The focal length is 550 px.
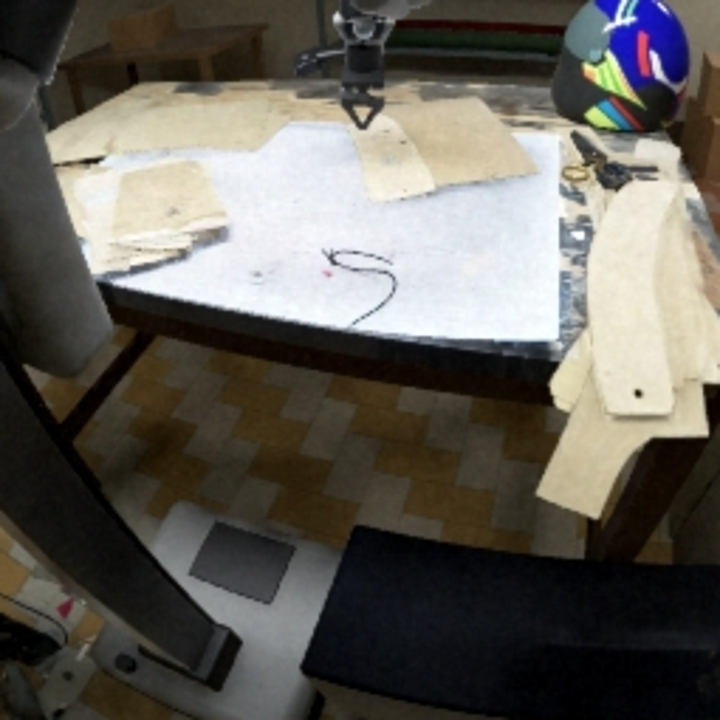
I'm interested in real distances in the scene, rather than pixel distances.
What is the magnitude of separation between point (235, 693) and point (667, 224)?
109.8 cm

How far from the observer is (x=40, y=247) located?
1.387 ft

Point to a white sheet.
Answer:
(504,292)

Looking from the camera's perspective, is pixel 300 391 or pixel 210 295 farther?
pixel 300 391

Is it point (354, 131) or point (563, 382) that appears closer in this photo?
point (563, 382)

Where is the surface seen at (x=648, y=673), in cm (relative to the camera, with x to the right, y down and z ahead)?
(40.7, 50.4, 66.4)

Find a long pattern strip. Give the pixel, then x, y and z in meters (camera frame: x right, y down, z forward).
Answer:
(625,278), at (0.295, -0.081, 0.554)

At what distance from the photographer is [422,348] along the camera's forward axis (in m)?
0.564

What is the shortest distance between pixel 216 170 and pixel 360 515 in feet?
3.104

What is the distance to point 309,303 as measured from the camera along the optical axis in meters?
0.618

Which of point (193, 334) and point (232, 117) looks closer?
point (193, 334)

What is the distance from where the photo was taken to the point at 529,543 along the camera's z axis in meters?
1.311

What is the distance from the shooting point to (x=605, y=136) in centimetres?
90.0

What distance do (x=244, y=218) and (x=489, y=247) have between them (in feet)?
1.181

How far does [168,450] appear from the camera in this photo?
1621 millimetres

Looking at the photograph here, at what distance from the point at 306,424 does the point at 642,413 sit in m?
1.292

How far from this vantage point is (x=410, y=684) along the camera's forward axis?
72.0cm

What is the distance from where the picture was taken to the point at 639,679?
661 millimetres

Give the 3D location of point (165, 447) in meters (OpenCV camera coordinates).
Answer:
(-0.600, 0.292, 1.629)
